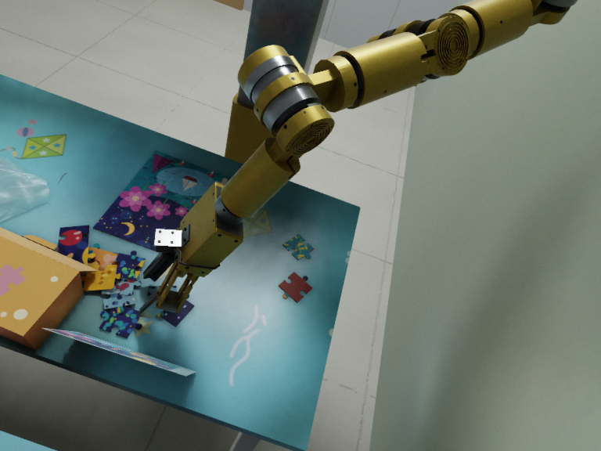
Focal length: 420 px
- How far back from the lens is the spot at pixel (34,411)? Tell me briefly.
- Depth: 1.17 m.
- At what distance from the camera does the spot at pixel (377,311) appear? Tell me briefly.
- Somewhere near 1.66 m.
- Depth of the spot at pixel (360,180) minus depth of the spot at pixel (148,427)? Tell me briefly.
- 0.93 m behind.
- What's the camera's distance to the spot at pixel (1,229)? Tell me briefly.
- About 0.66 m.
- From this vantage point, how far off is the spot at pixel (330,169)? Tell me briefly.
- Roughly 2.13 m from the viewpoint.
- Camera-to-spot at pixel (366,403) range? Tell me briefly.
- Around 1.41 m.
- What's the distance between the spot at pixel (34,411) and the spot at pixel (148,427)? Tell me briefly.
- The distance is about 0.31 m.
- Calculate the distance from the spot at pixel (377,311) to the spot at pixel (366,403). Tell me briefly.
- It's about 0.37 m.
